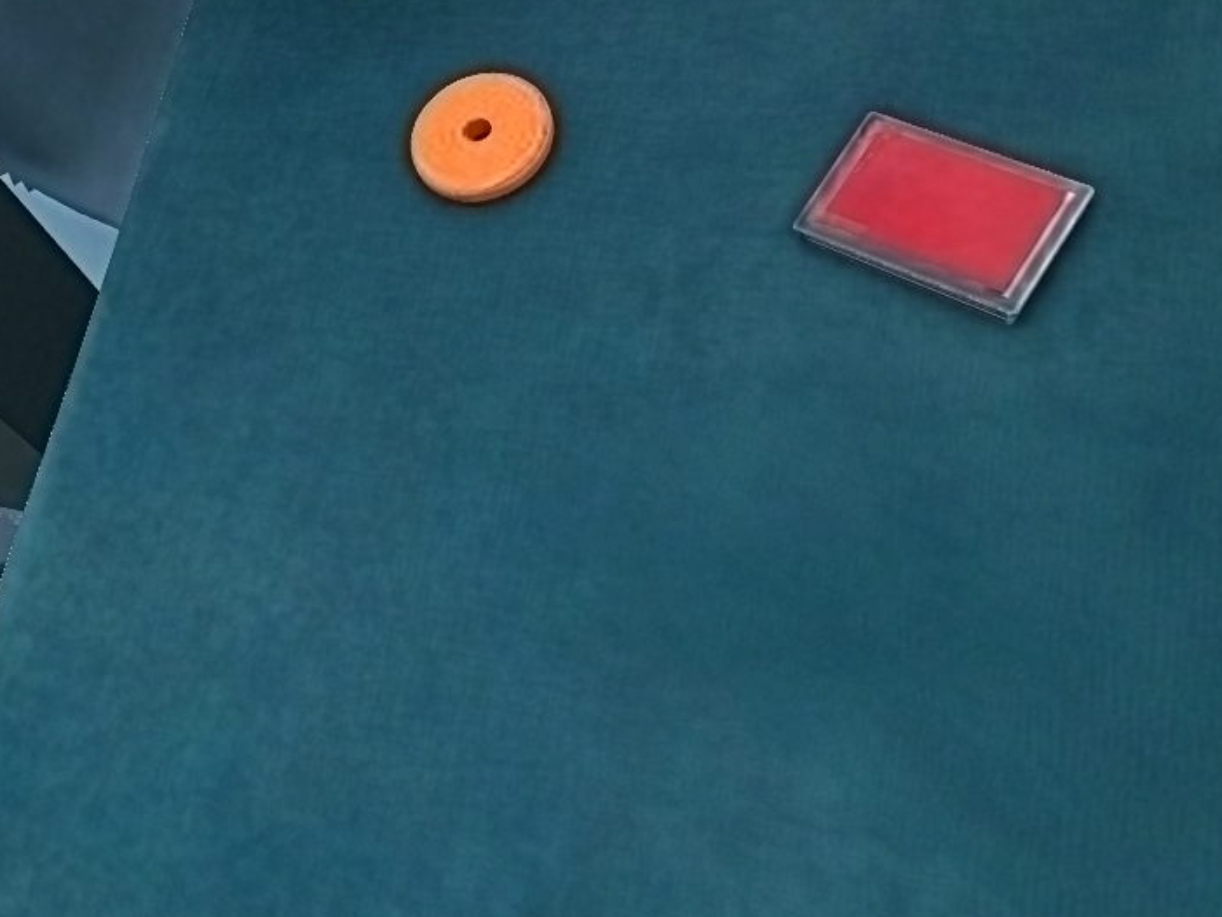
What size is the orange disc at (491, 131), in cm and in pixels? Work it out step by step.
Actual span ≈ 8.7 cm
Opposite edges: (416, 169), (547, 104)
Span in pixels = √((547 - 416)² + (169 - 104)²) = 146 px
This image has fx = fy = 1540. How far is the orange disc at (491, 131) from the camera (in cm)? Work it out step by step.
Distance = focal length · actual span / span in pixels = 1540 · 8.7 / 146 = 91.8 cm
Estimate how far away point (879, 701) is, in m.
0.755
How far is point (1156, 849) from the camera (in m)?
0.696
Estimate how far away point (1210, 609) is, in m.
0.728
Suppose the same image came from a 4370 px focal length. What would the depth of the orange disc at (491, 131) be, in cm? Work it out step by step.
Distance = focal length · actual span / span in pixels = 4370 · 8.7 / 146 = 260.4 cm
